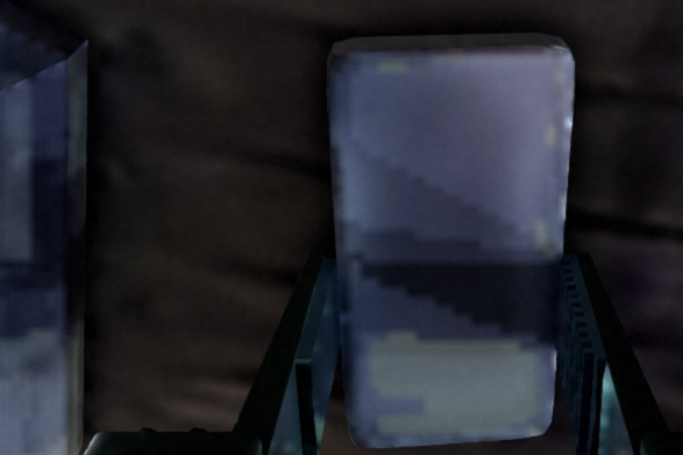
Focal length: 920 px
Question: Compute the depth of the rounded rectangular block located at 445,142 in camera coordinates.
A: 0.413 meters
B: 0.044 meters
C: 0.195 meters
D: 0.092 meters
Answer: C

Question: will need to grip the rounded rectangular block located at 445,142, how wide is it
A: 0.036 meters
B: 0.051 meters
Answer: B

